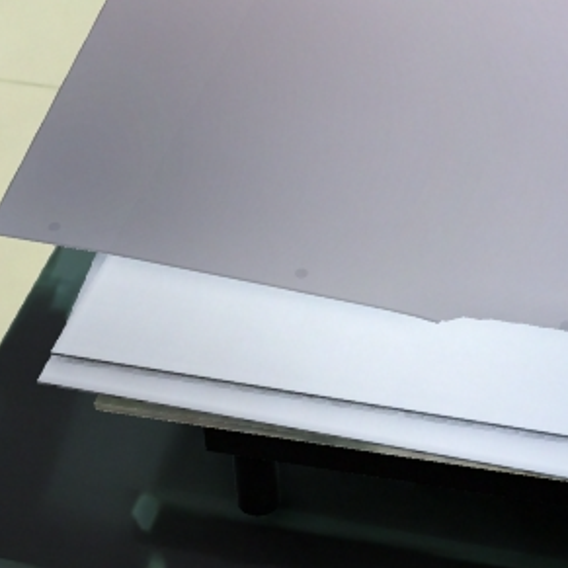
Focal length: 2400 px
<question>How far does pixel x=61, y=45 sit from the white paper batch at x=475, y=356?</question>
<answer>1.647 meters</answer>
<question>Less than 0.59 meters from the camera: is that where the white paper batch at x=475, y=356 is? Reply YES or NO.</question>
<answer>NO</answer>
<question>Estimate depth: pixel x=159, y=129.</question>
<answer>1.018 meters</answer>
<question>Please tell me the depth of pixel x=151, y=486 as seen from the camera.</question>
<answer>0.973 meters</answer>
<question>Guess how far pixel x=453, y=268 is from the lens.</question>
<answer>0.945 meters</answer>
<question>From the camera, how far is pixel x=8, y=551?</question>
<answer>0.949 meters</answer>
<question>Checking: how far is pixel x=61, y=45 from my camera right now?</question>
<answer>2.507 meters</answer>
